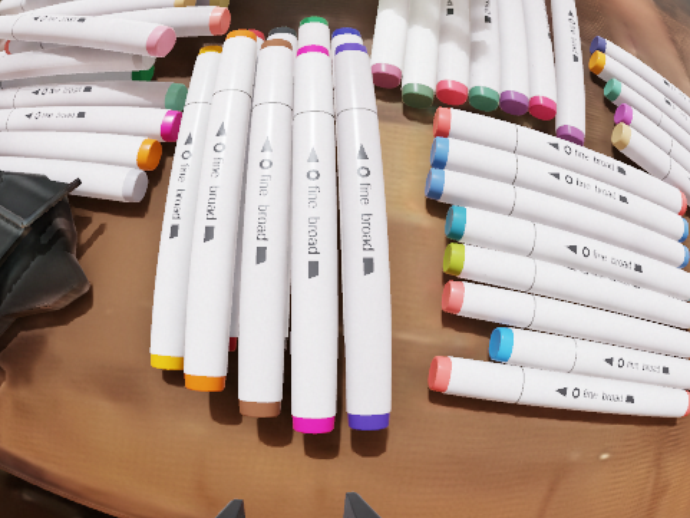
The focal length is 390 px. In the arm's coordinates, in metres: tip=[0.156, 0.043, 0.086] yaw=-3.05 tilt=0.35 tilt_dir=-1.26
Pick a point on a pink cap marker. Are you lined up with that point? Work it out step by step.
Pink cap marker: at (312, 260)
Where the gripper would land: (305, 461)
Offset right in the picture ≈ 0.005 m
Offset up in the picture ≈ 0.075 m
Picture right, in the arm's axes = (cos(yaw), sin(yaw)) = (cos(-3.05), sin(-3.05)) = (-0.996, -0.091)
Picture up, in the arm's axes = (-sin(yaw), cos(yaw)) = (0.091, -0.996)
Move = offset right × picture right + offset up × picture up = 0.005 × (-0.996, -0.091) + 0.075 × (0.091, -0.996) = (0.002, -0.075) m
Goal = tip + move = (0.156, 0.043) + (0.002, -0.075) = (0.158, -0.032) m
Length of the move = √(0.002² + (-0.075)²) = 0.075 m
Lined up (within 0.02 m)? 0.075 ≥ 0.02, so no
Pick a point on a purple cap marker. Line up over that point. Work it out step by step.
Purple cap marker: at (375, 412)
Where the gripper would land: (305, 461)
Offset right in the picture ≈ 0.024 m
Offset up in the picture ≈ 0.025 m
Picture right, in the arm's axes = (cos(yaw), sin(yaw)) = (cos(-3.05), sin(-3.05)) = (-0.996, -0.091)
Picture up, in the arm's axes = (-sin(yaw), cos(yaw)) = (0.091, -0.996)
Move = offset right × picture right + offset up × picture up = 0.024 × (-0.996, -0.091) + 0.025 × (0.091, -0.996) = (-0.022, -0.027) m
Goal = tip + move = (0.156, 0.043) + (-0.022, -0.027) = (0.134, 0.016) m
Length of the move = √((-0.022)² + (-0.027)²) = 0.035 m
Already lined up (within 0.02 m)? 0.035 ≥ 0.02, so no
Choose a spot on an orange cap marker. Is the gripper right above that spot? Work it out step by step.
Orange cap marker: at (215, 237)
Where the gripper would land: (305, 461)
Offset right in the picture ≈ -0.028 m
Offset up in the picture ≈ 0.084 m
Picture right, in the arm's axes = (cos(yaw), sin(yaw)) = (cos(-3.05), sin(-3.05)) = (-0.996, -0.091)
Picture up, in the arm's axes = (-sin(yaw), cos(yaw)) = (0.091, -0.996)
Move = offset right × picture right + offset up × picture up = -0.028 × (-0.996, -0.091) + 0.084 × (0.091, -0.996) = (0.036, -0.081) m
Goal = tip + move = (0.156, 0.043) + (0.036, -0.081) = (0.192, -0.038) m
Length of the move = √(0.036² + (-0.081)²) = 0.089 m
Lined up (within 0.02 m)? 0.089 ≥ 0.02, so no
